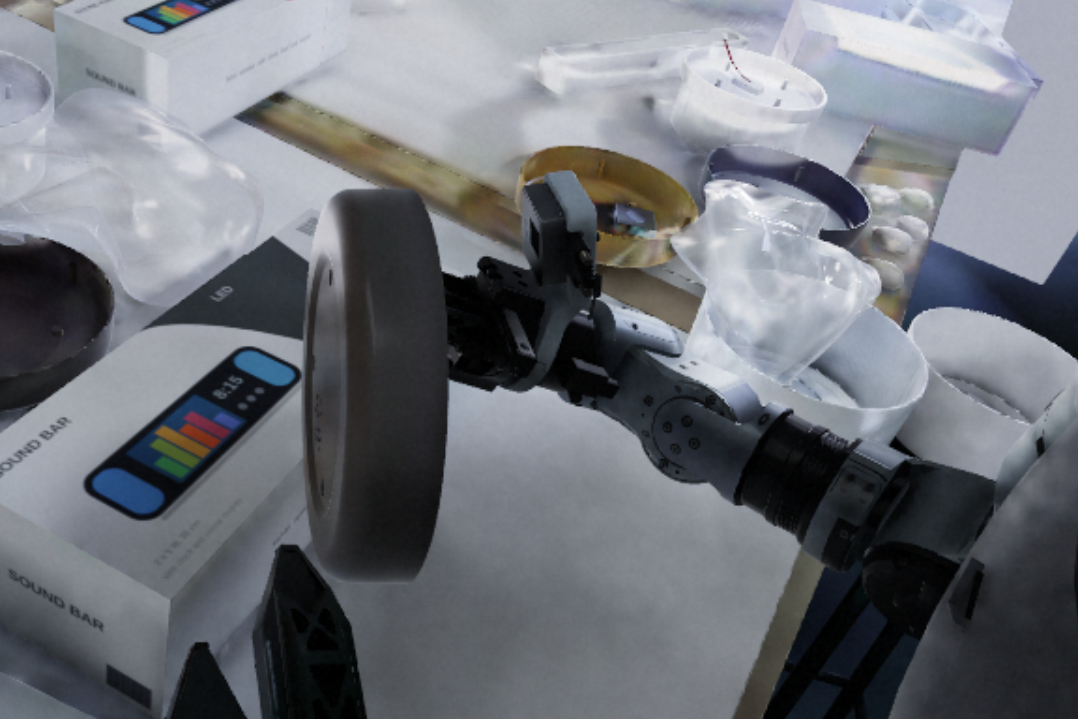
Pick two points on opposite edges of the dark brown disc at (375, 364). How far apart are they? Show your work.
Actual size: about 16.0 cm
Opposite edges: (375, 189), (375, 584)
Size in pixels = 584 - 189 = 395 px
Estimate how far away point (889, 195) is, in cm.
120.3
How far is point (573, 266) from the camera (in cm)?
51.6
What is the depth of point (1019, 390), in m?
1.028
